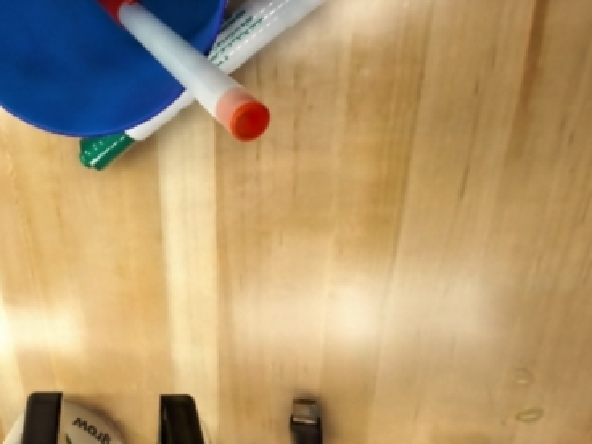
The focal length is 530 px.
<question>The black usb cable near [300, 420]: how much farther than the spot at pixel [417, 238]?
A) 0.023 m
B) 0.041 m</question>
<answer>B</answer>
<question>The spot at pixel [0, 24]: how much farther than the white pen near [208, 90]?
A) 0.062 m
B) 0.039 m
C) 0.154 m
D) 0.098 m</question>
<answer>B</answer>
<question>The spot at pixel [478, 435]: how much farther than the spot at pixel [431, 176]?
A) 0.043 m
B) 0.086 m
C) 0.061 m
D) 0.122 m</question>
<answer>C</answer>
<question>The spot at pixel [353, 369]: how much farther than the spot at pixel [523, 185]?
A) 0.044 m
B) 0.069 m</question>
<answer>A</answer>
<question>From the camera, how far is the spot at pixel [583, 407]?
A) 0.301 m
B) 2.639 m
C) 1.280 m
D) 0.621 m</question>
<answer>A</answer>
